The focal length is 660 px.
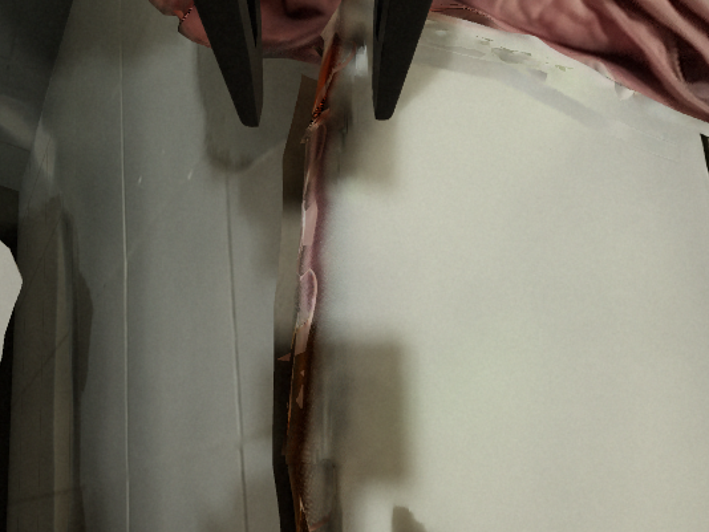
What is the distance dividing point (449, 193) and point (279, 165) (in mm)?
142

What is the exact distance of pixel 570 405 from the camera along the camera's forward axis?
150 millimetres

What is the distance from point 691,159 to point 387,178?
0.11 meters

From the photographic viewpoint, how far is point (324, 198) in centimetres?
15.9

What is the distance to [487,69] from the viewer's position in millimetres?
182

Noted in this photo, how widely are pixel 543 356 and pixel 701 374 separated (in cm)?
5.1

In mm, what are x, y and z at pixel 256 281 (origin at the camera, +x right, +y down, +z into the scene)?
(-45, 7, 306)

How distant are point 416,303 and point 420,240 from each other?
1.6 cm

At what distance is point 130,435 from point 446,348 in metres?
0.39

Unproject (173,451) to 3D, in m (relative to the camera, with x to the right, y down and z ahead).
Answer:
(-0.108, 0.111, 0.394)

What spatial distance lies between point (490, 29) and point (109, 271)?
47.4 cm

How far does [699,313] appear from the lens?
0.18 m

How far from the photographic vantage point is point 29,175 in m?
1.19

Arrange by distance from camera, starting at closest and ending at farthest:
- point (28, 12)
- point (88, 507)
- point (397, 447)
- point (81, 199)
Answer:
point (397, 447)
point (88, 507)
point (81, 199)
point (28, 12)

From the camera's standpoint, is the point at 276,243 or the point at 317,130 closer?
the point at 317,130

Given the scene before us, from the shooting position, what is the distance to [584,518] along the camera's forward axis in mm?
141

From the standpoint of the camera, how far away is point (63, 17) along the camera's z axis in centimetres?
89.6

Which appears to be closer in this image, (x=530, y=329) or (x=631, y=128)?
(x=530, y=329)

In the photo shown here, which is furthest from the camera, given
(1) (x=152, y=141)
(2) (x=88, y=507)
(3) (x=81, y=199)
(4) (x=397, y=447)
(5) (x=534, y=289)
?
(3) (x=81, y=199)

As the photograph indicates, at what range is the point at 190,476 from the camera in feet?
1.20

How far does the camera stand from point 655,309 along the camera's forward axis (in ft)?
0.58

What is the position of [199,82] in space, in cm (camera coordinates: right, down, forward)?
(-9.3, -11.0, 39.6)

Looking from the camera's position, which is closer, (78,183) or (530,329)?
(530,329)
